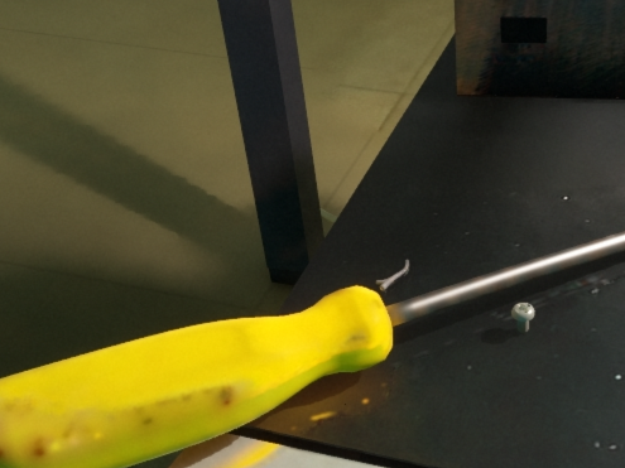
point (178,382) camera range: 242 mm.
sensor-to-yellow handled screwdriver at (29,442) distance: 233 mm.
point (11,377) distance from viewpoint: 244 mm.
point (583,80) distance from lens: 358 mm.
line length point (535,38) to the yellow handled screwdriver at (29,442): 211 mm.
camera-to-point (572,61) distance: 355 mm.
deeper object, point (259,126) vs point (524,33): Point (259,126).
